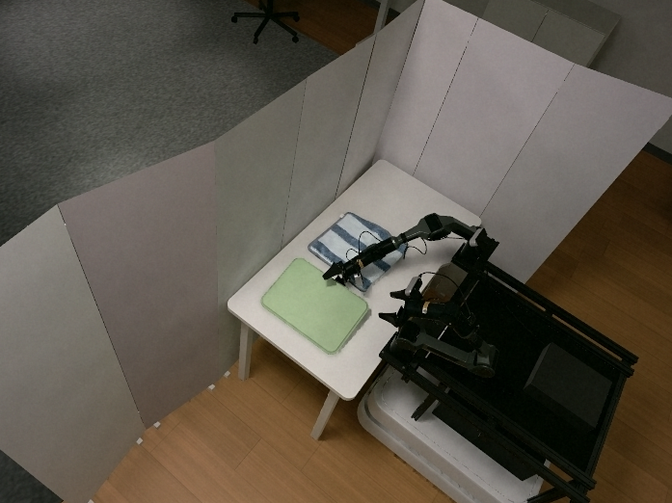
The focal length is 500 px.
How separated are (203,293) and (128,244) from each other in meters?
0.501

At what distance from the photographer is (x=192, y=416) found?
2.412 meters

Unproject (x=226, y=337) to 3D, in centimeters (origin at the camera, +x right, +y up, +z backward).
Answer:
(-49.2, -38.5, -223.4)

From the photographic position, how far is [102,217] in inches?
47.05

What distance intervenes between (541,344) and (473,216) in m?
0.714

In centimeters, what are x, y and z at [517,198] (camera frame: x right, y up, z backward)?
(85.2, 25.2, -237.0)

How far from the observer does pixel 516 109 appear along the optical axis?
208.0 centimetres

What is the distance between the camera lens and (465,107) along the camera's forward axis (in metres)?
2.204

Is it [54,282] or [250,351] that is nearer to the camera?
[54,282]

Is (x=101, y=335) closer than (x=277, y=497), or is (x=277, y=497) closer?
(x=101, y=335)

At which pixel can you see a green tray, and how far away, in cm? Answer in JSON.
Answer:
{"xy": [306, 291], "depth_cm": 200.3}

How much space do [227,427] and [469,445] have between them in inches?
44.31

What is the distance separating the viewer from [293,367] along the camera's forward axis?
2654 mm

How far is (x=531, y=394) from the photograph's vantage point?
192.3cm

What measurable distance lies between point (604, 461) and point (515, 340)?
1.150 meters

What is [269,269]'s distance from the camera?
6.873 ft

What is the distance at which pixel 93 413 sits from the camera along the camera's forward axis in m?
1.732

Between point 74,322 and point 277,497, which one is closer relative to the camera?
point 74,322
